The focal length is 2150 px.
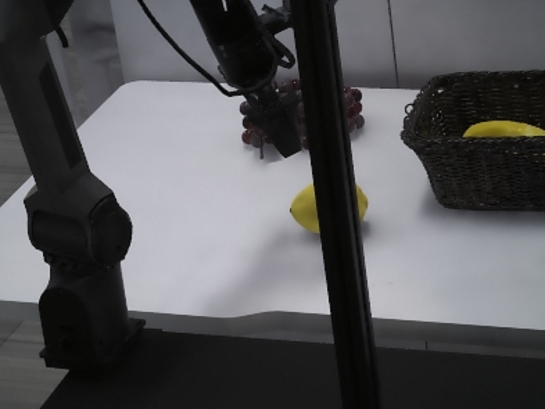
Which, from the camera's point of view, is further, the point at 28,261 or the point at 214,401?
the point at 28,261

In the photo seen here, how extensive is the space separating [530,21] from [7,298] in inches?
29.76

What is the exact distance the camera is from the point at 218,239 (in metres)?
2.457

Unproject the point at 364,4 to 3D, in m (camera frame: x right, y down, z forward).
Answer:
(0.117, -0.256, 2.756)

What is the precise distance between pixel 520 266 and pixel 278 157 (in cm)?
43.2

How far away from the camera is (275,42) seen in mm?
2266

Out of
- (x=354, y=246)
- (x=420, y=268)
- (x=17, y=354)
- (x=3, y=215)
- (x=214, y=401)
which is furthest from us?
(x=17, y=354)

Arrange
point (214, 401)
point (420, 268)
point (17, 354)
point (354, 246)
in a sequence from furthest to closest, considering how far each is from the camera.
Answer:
point (17, 354), point (420, 268), point (214, 401), point (354, 246)

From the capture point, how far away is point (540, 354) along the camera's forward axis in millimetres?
2902

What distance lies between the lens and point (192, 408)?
2.104 meters

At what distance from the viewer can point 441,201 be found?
2.448 metres

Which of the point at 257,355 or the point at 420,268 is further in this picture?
the point at 420,268

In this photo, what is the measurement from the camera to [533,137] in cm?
235.9

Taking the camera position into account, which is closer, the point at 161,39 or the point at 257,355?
the point at 257,355

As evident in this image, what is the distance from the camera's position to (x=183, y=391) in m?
2.134

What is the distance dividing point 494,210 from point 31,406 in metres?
1.402

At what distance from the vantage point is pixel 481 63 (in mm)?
2730

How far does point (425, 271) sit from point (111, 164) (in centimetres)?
51.8

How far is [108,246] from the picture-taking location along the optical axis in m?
2.140

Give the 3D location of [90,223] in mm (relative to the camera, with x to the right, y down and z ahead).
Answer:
(-179, 19, 2117)

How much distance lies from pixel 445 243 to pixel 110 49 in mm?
1716

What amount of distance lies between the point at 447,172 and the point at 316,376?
0.387m

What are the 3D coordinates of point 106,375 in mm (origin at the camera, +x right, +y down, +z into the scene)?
(-169, 174, 2181)
